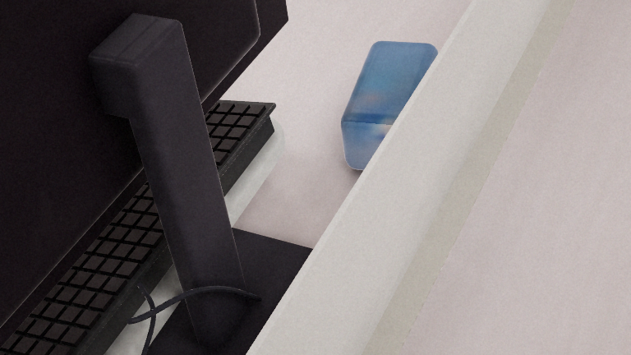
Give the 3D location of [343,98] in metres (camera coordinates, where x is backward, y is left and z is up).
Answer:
(-1.083, -0.032, 0.089)

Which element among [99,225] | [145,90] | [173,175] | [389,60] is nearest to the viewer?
[145,90]

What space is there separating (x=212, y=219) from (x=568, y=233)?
33.9 centimetres

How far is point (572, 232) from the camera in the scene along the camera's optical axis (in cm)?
88.6

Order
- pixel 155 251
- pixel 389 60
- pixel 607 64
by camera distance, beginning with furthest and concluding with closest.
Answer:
1. pixel 607 64
2. pixel 389 60
3. pixel 155 251

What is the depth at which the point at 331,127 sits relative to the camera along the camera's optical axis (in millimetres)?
1045

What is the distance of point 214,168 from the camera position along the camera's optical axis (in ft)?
2.44

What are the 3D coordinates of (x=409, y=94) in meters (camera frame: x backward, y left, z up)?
(-0.956, -0.093, 0.082)

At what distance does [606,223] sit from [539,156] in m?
0.11

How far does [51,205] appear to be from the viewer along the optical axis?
0.64m

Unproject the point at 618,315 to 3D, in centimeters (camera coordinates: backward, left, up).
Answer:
(-80.8, -25.4, -11.5)

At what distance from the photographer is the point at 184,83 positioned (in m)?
0.68

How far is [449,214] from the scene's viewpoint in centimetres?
91.7

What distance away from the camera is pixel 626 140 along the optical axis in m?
0.97

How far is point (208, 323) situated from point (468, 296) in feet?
0.75

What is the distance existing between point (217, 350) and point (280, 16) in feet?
1.09

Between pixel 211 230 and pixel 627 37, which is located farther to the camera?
pixel 627 37

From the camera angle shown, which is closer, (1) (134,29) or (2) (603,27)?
(1) (134,29)

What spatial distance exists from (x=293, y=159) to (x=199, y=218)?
28.6 cm

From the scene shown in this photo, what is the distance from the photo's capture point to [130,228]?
0.84m

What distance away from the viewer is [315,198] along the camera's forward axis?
3.157ft

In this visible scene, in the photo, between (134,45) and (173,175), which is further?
(173,175)

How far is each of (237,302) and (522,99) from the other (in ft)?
1.33
